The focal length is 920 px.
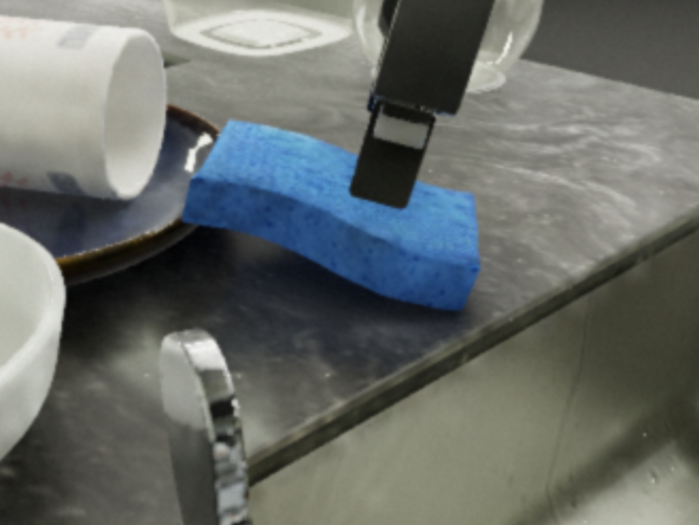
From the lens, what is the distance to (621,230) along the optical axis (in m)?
0.438

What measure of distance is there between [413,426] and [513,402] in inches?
2.71

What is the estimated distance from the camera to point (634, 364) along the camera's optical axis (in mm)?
478

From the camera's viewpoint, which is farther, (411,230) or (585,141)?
(585,141)

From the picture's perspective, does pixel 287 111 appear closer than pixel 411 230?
No

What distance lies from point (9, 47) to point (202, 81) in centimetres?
23.9

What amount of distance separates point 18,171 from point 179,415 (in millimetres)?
291

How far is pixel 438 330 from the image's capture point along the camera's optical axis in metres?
0.353

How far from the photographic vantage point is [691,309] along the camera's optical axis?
50.4 cm

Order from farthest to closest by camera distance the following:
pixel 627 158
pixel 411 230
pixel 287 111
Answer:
pixel 287 111 → pixel 627 158 → pixel 411 230

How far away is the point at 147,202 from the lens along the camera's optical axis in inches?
16.77

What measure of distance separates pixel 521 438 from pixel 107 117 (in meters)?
0.249

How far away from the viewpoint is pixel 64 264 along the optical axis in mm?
333

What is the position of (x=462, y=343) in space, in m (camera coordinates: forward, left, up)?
(0.349, -0.040, -0.029)

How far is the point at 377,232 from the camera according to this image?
0.352 meters

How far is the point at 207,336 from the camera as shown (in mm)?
138

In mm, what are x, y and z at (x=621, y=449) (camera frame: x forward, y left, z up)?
(500, -135, -94)
